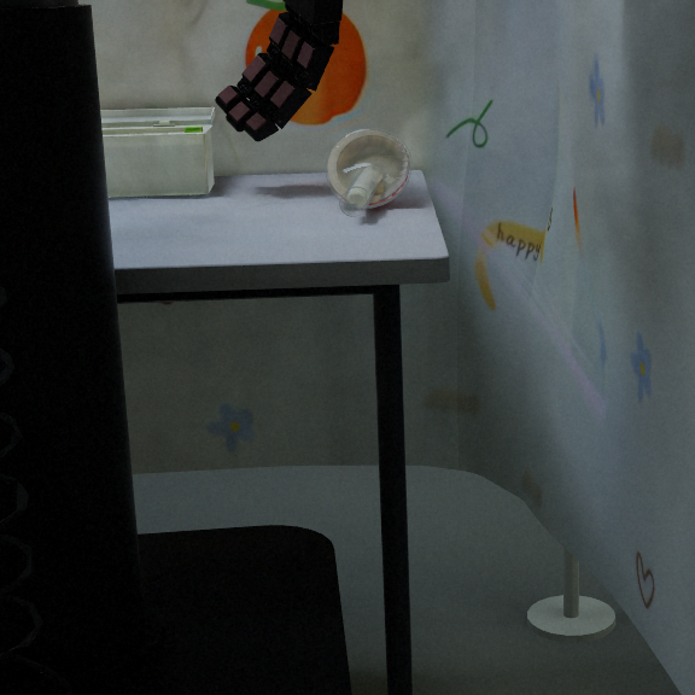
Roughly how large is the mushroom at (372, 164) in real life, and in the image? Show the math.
Physical size ≈ 9.9 cm
Endpoints: (329, 186), (407, 147)
Size in the image = √((407 - 329)² + (186 - 147)²) = 87 px
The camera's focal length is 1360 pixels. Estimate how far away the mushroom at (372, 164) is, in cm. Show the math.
Distance from the camera = focal length · physical size / size in the image = 1360 · 9.9 / 87 = 154.8 cm
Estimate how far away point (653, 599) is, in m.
1.376
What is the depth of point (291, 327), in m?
1.873
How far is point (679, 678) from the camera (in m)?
1.308
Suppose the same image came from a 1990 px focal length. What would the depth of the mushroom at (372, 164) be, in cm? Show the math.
Distance from the camera = focal length · physical size / size in the image = 1990 · 9.9 / 87 = 226.4 cm
